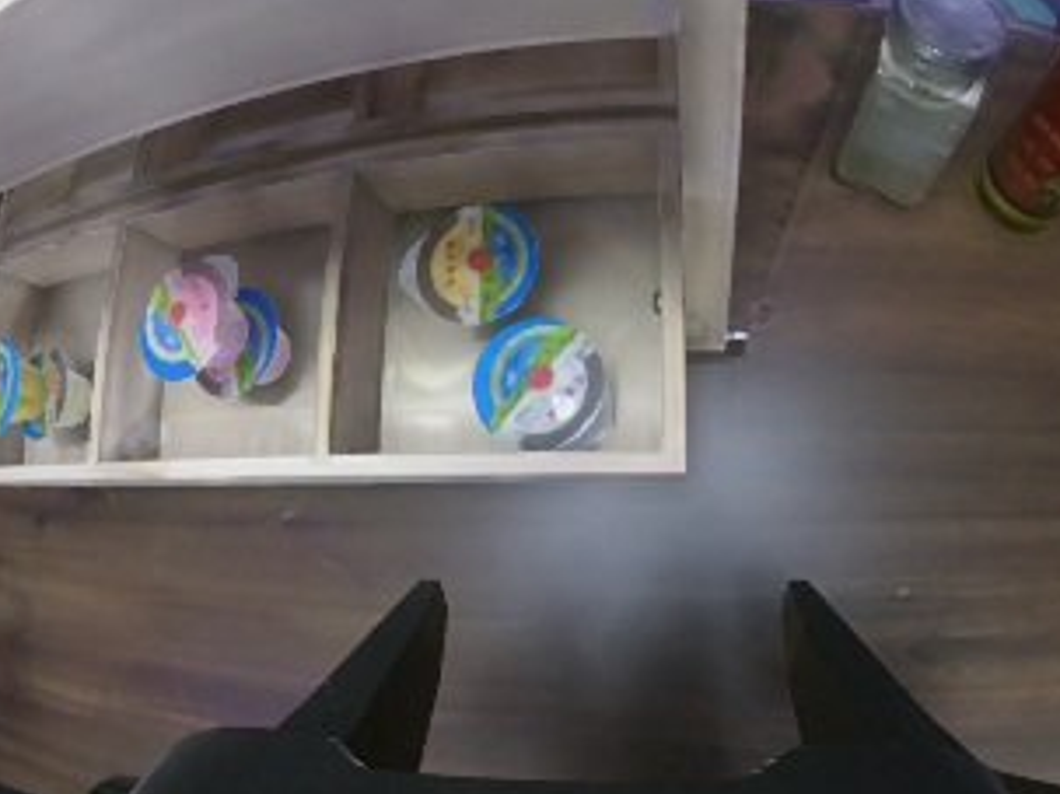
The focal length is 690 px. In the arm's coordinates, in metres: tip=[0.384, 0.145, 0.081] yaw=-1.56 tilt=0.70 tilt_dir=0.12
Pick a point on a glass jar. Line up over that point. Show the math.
Glass jar: pixel (883, 134)
Going straight down, the gripper lands at: (651, 564)
Error right in the picture ≈ 0.093 m
Error up in the picture ≈ 0.163 m
Picture right, in the arm's axes = (cos(yaw), sin(yaw)) = (cos(-1.56), sin(-1.56)) = (0.011, -1.000)
Picture up, in the arm's axes = (-sin(yaw), cos(yaw)) = (1.000, 0.011)
Move = error right × picture right + error up × picture up = 0.093 × (0.011, -1.000) + 0.163 × (1.000, 0.011) = (0.164, -0.091) m
Goal = tip + move = (0.384, 0.145) + (0.164, -0.091) = (0.548, 0.054) m
Length of the move = √(0.164² + (-0.091)²) = 0.188 m
Lined up before moving (within 0.02 m)? 0.188 ≥ 0.02, so no
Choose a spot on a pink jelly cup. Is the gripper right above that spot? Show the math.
Pink jelly cup: pixel (264, 341)
Going straight down, the gripper lands at: (651, 564)
Error right in the picture ≈ -0.160 m
Error up in the picture ≈ 0.091 m
Picture right, in the arm's axes = (cos(yaw), sin(yaw)) = (cos(-1.56), sin(-1.56)) = (0.011, -1.000)
Picture up, in the arm's axes = (-sin(yaw), cos(yaw)) = (1.000, 0.011)
Move = error right × picture right + error up × picture up = -0.160 × (0.011, -1.000) + 0.091 × (1.000, 0.011) = (0.089, 0.161) m
Goal = tip + move = (0.384, 0.145) + (0.089, 0.161) = (0.473, 0.306) m
Length of the move = √(0.089² + 0.161²) = 0.184 m
Lined up (within 0.02 m)? 0.184 ≥ 0.02, so no
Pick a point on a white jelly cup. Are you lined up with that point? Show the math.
White jelly cup: pixel (561, 407)
Going straight down, the gripper lands at: (651, 564)
Error right in the picture ≈ -0.030 m
Error up in the picture ≈ 0.057 m
Picture right, in the arm's axes = (cos(yaw), sin(yaw)) = (cos(-1.56), sin(-1.56)) = (0.011, -1.000)
Picture up, in the arm's axes = (-sin(yaw), cos(yaw)) = (1.000, 0.011)
Move = error right × picture right + error up × picture up = -0.030 × (0.011, -1.000) + 0.057 × (1.000, 0.011) = (0.057, 0.031) m
Goal = tip + move = (0.384, 0.145) + (0.057, 0.031) = (0.441, 0.176) m
Length of the move = √(0.057² + 0.031²) = 0.065 m
Lined up (within 0.02 m)? 0.065 ≥ 0.02, so no
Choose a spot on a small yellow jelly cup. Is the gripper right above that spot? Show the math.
Small yellow jelly cup: pixel (463, 264)
Going straight down, the gripper lands at: (651, 564)
Error right in the picture ≈ -0.070 m
Error up in the picture ≈ 0.115 m
Picture right, in the arm's axes = (cos(yaw), sin(yaw)) = (cos(-1.56), sin(-1.56)) = (0.011, -1.000)
Picture up, in the arm's axes = (-sin(yaw), cos(yaw)) = (1.000, 0.011)
Move = error right × picture right + error up × picture up = -0.070 × (0.011, -1.000) + 0.115 × (1.000, 0.011) = (0.114, 0.071) m
Goal = tip + move = (0.384, 0.145) + (0.114, 0.071) = (0.498, 0.216) m
Length of the move = √(0.114² + 0.071²) = 0.134 m
Lined up (within 0.02 m)? 0.134 ≥ 0.02, so no
